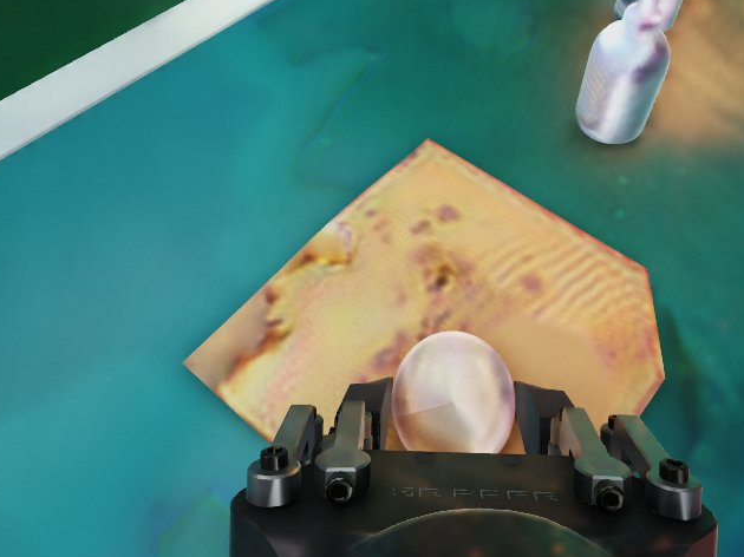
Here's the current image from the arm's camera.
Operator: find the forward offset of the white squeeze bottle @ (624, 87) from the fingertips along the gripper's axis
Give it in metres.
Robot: Roughly 0.062 metres
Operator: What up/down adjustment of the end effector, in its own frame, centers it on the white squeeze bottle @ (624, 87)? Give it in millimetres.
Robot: Up by 130 millimetres
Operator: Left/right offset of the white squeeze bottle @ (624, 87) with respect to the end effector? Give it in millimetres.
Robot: Right by 86 millimetres
